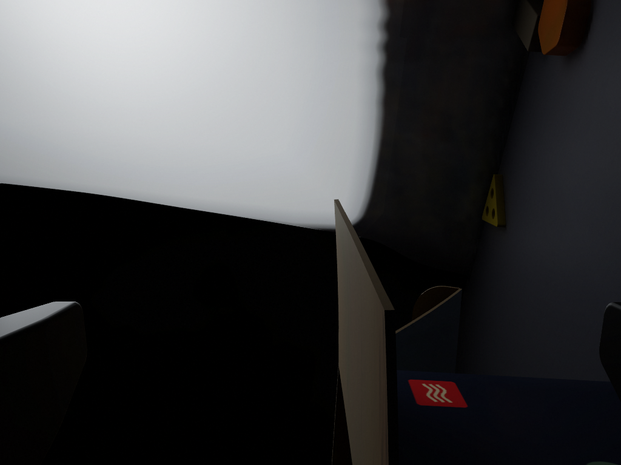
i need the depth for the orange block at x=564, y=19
about 40.3 centimeters
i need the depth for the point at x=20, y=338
about 8.2 centimeters
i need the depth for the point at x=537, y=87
about 48.9 centimeters
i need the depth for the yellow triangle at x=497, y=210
about 55.4 centimeters
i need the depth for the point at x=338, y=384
about 22.6 centimeters
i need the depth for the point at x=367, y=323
about 11.7 centimeters
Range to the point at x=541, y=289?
about 45.7 centimeters
